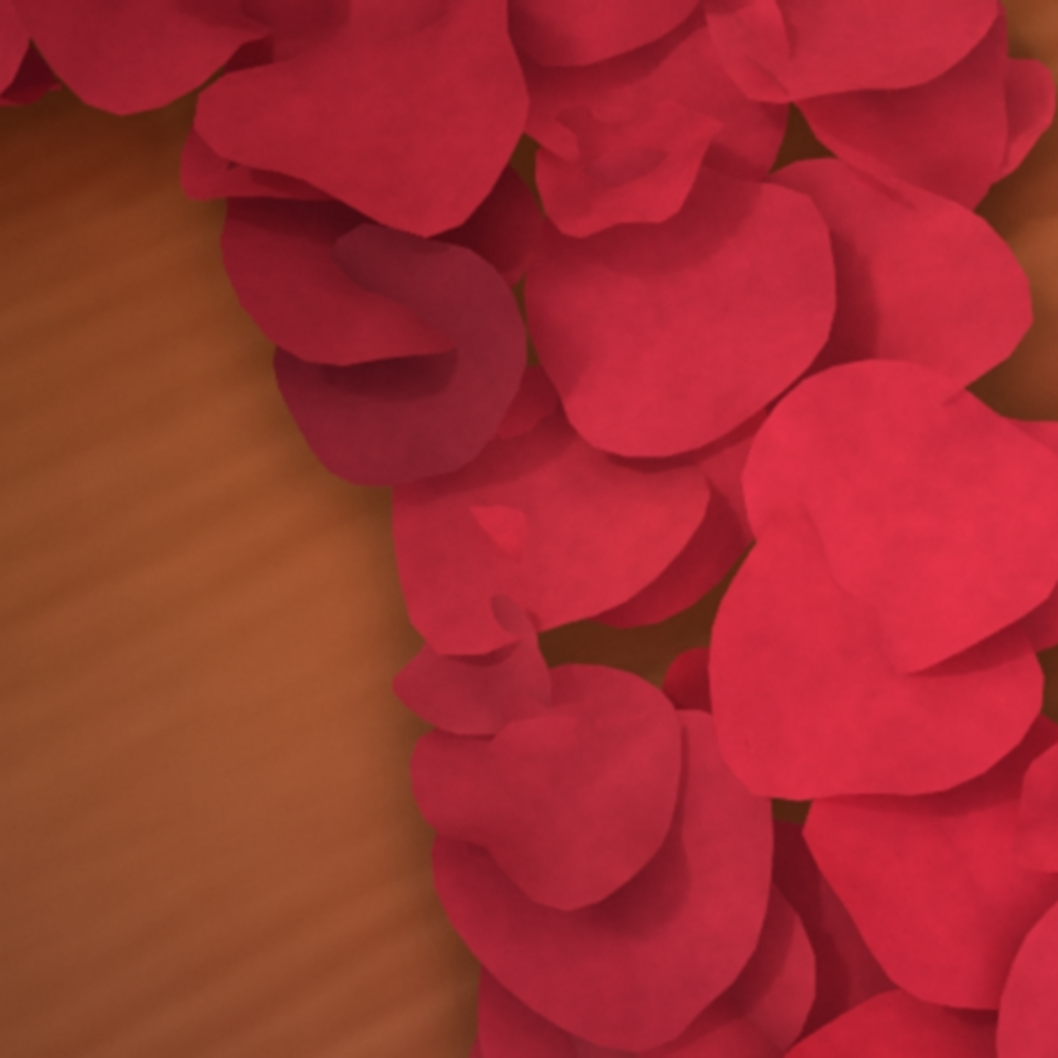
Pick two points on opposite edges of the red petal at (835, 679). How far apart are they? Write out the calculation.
Actual size ≈ 3.7 cm
Opposite edges: (716, 614), (991, 765)
Apparent size = √((991 - 716)² + (765 - 614)²) = 314 px
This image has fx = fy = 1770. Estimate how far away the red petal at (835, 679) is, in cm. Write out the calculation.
Depth = focal length · actual size / apparent size = 1770 · 3.7 / 314 = 20.9 cm
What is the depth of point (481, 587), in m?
0.22
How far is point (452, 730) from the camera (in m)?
0.21
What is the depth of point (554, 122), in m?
0.23
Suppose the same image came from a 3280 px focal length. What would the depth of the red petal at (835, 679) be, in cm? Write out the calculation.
Depth = focal length · actual size / apparent size = 3280 · 3.7 / 314 = 38.6 cm
